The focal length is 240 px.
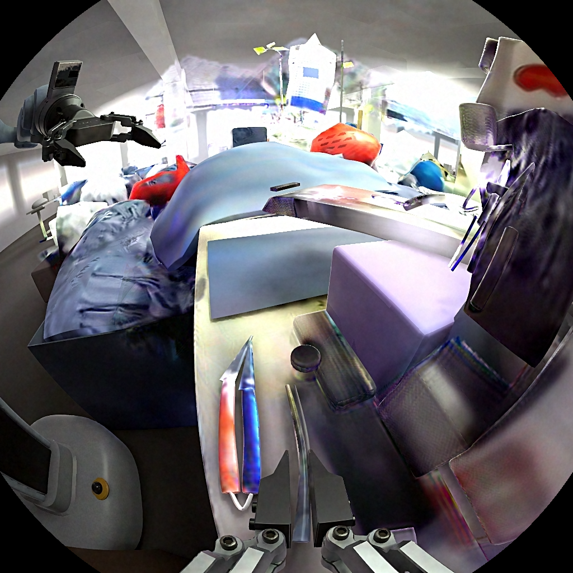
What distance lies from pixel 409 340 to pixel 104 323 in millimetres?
640

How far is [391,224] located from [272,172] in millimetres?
462

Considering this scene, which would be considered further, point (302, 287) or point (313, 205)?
point (302, 287)

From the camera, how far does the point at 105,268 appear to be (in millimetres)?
579

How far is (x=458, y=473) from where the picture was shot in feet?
0.222

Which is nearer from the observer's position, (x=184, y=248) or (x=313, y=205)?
(x=313, y=205)

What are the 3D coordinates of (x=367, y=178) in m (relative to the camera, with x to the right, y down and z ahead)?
(0.252, -0.334, 0.647)

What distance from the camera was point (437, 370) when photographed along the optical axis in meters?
0.103

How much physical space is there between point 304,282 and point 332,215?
3.49 inches

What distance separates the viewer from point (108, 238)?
672 millimetres

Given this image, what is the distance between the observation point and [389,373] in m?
0.128

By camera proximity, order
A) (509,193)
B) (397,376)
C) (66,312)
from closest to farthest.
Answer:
(509,193) < (397,376) < (66,312)

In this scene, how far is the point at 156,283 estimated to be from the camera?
575 millimetres

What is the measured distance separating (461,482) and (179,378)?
0.710m

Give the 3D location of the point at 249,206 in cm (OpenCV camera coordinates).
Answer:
(-8.2, -17.6, 49.5)

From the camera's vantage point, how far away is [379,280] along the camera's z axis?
0.136 m

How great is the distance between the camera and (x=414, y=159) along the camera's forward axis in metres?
0.839
